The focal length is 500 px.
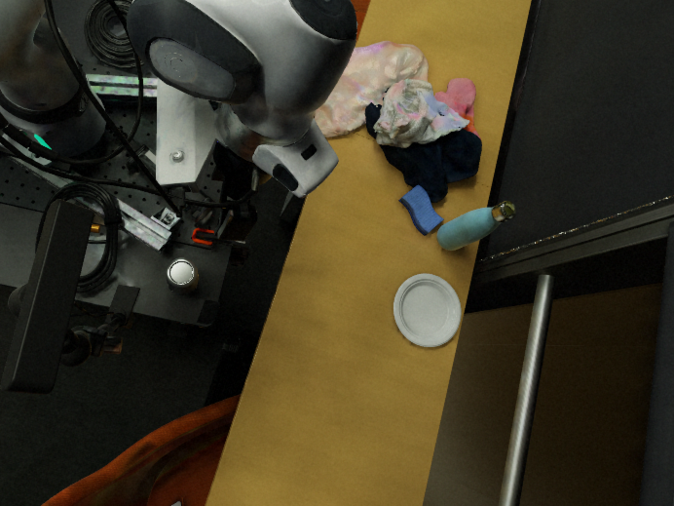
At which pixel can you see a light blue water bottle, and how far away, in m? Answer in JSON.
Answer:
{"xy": [469, 222], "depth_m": 1.114}

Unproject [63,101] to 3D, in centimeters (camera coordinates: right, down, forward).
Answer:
(-40.0, -22.1, 72.8)

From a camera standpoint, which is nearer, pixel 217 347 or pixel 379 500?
pixel 379 500

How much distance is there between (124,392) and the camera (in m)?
1.69

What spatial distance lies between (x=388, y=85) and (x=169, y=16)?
97.1 cm

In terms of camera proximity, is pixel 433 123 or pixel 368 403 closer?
pixel 368 403

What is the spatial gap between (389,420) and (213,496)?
15.91 inches

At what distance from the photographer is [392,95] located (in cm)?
122.1

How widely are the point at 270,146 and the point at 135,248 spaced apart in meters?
0.54

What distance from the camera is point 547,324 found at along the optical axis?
110.1cm

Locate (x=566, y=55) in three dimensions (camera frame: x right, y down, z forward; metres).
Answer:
(0.592, -0.511, 1.306)

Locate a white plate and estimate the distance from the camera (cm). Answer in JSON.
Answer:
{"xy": [417, 296], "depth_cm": 122.3}

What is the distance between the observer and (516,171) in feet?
4.44

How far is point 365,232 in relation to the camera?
4.010ft

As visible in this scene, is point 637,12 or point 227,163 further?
point 637,12

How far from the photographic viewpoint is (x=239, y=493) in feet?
3.40

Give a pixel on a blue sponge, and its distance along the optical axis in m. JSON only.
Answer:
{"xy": [423, 203], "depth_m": 1.255}

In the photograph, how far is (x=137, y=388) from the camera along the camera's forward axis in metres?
1.70

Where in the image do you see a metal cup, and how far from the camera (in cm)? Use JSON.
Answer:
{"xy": [176, 280], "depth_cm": 84.7}

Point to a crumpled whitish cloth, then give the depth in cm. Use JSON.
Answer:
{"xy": [399, 124], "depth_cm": 114.4}

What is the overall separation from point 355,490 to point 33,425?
1126 mm

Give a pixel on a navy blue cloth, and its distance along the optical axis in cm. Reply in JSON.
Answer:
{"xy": [463, 154], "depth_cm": 125.6}

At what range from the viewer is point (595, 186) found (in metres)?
1.01
